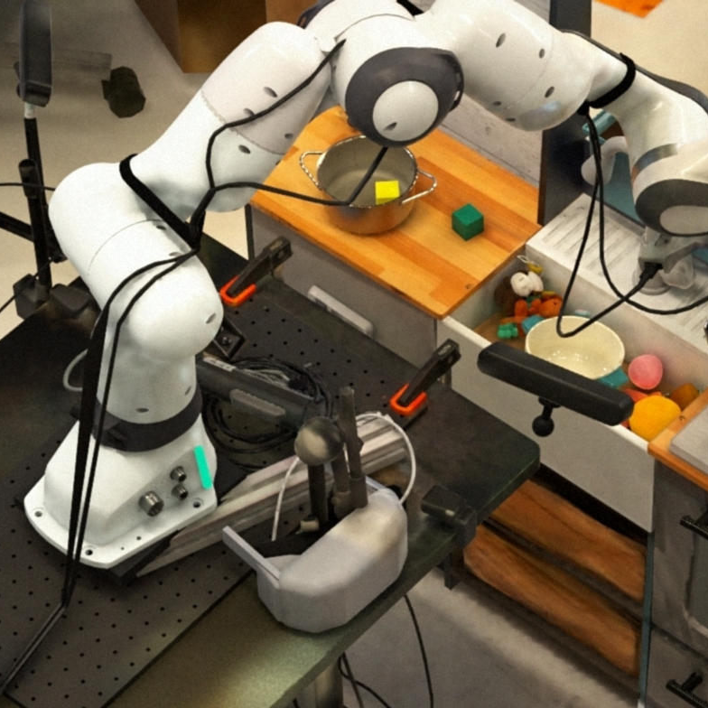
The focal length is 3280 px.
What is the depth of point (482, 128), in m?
4.20
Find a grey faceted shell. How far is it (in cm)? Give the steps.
Pixel: (298, 573)
Edges: (257, 585), (407, 529)
Size in the image = √((407 − 257)² + (585 − 529)²) = 160 px
Physical size ≈ 17.4 cm
Distance = focal length × physical size ÷ size in the image = 3280 × 17.4 ÷ 160 = 356.7 cm
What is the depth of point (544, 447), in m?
4.08
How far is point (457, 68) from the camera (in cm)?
330.2
